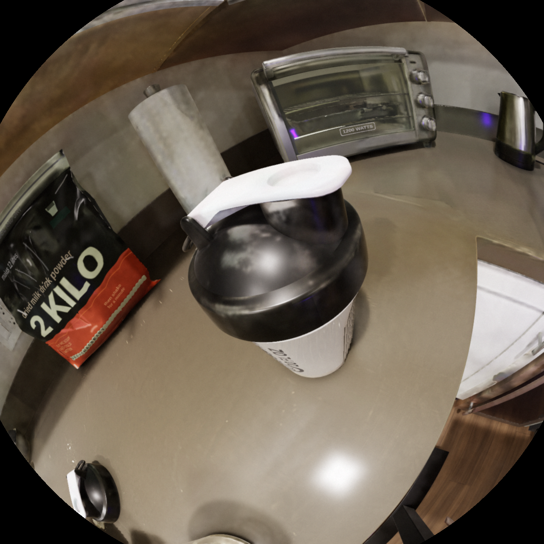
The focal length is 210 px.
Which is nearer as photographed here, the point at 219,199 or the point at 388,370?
the point at 219,199

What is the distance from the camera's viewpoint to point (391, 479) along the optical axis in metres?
0.087

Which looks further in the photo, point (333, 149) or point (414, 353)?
point (333, 149)

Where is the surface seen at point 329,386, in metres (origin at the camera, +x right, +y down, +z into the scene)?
(0.050, 0.100, 0.163)

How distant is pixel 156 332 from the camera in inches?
11.20

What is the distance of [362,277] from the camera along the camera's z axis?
87 mm

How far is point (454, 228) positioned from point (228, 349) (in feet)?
1.108

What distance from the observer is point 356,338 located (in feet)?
0.606

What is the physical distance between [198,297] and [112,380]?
1.040ft

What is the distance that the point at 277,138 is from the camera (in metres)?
0.398

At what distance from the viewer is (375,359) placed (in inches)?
6.42

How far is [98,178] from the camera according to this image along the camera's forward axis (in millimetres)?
345

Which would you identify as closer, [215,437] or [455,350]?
[455,350]

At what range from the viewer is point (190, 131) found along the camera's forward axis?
12.03 inches

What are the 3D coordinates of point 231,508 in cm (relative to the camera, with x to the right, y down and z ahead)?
(-3.5, 20.7, 10.1)

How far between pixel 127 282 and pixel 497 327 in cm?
71.7

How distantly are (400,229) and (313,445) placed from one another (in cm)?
27.6
